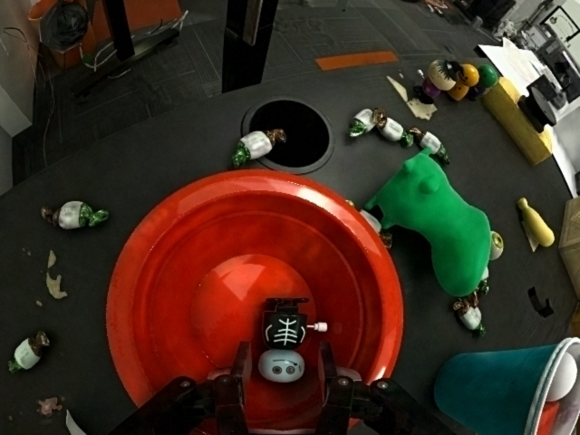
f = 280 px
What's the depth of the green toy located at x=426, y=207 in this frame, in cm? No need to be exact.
19

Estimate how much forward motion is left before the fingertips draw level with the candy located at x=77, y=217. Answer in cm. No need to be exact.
1

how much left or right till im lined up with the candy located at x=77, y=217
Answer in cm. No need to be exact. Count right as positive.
-16

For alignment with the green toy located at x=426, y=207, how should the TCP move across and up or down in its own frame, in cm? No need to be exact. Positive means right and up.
(10, 9)

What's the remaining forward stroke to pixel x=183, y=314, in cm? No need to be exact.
1

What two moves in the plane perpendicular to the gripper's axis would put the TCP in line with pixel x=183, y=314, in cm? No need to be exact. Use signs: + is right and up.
(-7, 2)

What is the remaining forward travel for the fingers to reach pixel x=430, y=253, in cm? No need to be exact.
8

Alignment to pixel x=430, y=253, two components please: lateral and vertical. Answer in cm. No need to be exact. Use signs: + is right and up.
(13, 5)

